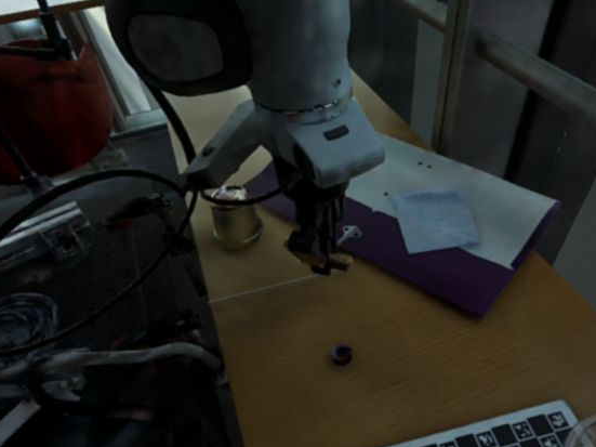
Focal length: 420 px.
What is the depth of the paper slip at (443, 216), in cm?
66.7
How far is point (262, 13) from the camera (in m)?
0.282
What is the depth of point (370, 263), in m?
0.606
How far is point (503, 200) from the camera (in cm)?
66.0
